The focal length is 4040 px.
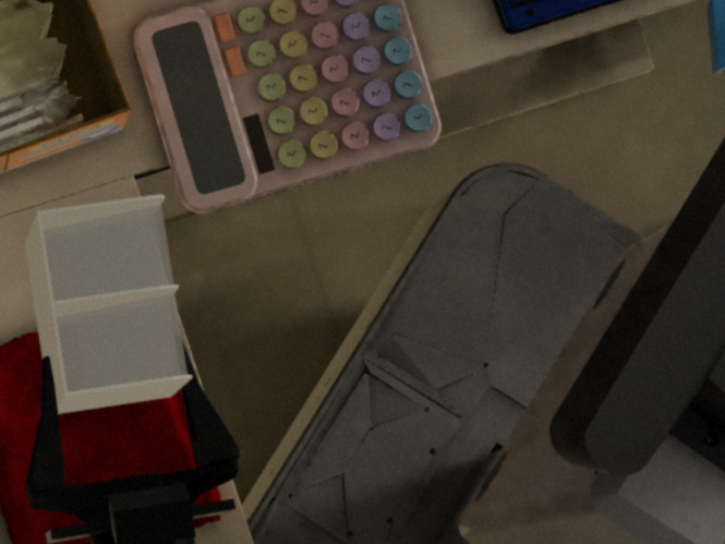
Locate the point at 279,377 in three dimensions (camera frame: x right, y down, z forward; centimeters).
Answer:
(-6.6, 8.4, 320.8)

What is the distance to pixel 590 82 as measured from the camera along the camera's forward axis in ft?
10.635

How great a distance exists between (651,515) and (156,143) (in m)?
0.795

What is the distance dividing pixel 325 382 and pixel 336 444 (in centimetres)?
11.3

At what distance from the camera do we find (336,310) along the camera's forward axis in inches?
126.72

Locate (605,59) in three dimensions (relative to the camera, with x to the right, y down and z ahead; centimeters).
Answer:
(19.5, -17.1, 324.5)

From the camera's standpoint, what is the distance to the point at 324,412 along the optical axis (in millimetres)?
2962

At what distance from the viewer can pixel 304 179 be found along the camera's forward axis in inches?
97.02

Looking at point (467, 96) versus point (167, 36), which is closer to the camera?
point (167, 36)

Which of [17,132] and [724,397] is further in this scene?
[17,132]

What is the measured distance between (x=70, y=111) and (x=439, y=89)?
804 mm

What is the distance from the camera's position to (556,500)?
1833mm

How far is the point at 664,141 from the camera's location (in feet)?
10.704

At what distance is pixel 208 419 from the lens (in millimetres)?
2223

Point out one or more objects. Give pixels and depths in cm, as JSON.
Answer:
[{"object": "white plastic organizer", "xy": [110, 272], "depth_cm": 222.6}, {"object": "pink calculator", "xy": [303, 37], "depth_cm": 246.7}]

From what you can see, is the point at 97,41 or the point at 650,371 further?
the point at 97,41

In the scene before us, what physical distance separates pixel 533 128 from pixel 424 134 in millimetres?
783

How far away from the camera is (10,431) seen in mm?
2425
